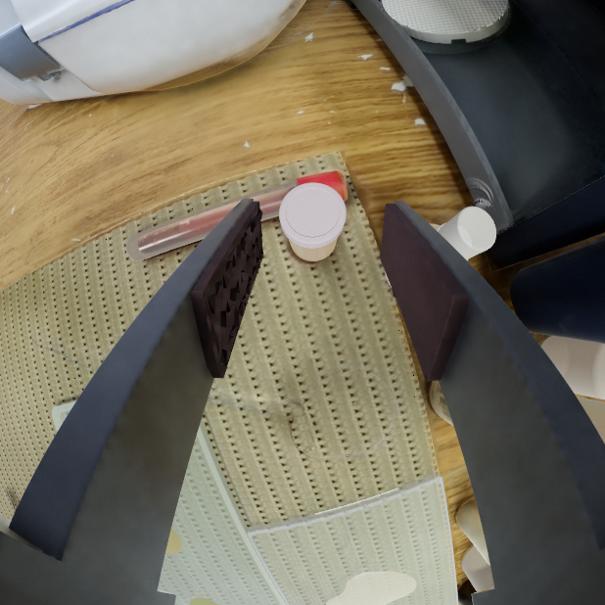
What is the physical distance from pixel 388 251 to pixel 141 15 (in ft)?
0.466

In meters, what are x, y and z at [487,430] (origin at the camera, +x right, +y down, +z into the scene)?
(0.026, 0.018, 0.035)

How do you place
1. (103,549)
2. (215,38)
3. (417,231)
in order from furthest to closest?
(215,38) → (417,231) → (103,549)

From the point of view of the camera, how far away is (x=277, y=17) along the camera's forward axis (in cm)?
11.2

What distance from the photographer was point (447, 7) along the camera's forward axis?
0.317 ft

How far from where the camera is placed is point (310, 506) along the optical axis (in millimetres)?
124

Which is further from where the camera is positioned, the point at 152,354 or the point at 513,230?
the point at 513,230

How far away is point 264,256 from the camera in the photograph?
136 mm

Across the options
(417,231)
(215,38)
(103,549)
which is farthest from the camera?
(215,38)

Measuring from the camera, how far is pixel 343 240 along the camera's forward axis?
0.443 ft

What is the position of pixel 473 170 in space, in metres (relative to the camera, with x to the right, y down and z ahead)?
(0.077, -0.060, 0.115)

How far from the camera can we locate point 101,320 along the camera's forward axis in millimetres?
136

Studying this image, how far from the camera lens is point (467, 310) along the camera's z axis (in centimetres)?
4.4

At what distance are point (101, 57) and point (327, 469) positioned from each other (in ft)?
0.753

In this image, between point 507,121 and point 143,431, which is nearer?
point 143,431

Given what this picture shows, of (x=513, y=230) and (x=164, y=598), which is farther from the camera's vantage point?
(x=513, y=230)

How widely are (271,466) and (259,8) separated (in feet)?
0.729

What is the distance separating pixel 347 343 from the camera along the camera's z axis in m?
0.131

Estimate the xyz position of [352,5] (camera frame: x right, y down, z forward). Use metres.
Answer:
(0.038, -0.228, 0.153)

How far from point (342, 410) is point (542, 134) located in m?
0.169

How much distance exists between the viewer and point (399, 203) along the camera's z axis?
0.085m

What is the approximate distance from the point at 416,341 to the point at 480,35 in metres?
0.168
